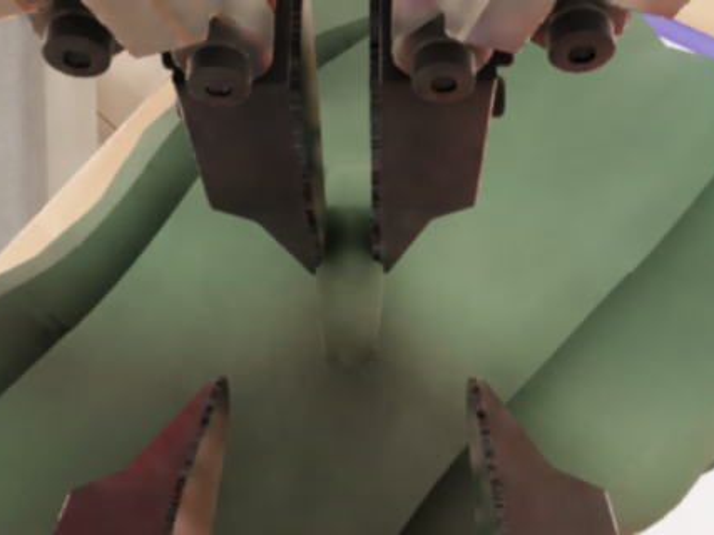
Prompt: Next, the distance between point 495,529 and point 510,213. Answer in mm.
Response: Roughly 80 mm.

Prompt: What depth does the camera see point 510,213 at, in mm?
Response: Somewhere near 182 mm.

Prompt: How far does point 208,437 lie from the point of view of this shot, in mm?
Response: It's 134 mm away.

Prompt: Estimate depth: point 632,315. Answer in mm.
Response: I'd estimate 207 mm.

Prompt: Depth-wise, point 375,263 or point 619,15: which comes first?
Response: Point 619,15, I think.

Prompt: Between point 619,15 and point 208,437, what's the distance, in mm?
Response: About 75 mm.

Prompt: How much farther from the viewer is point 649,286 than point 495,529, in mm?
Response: About 97 mm.

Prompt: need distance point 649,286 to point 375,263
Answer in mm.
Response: Close to 82 mm.

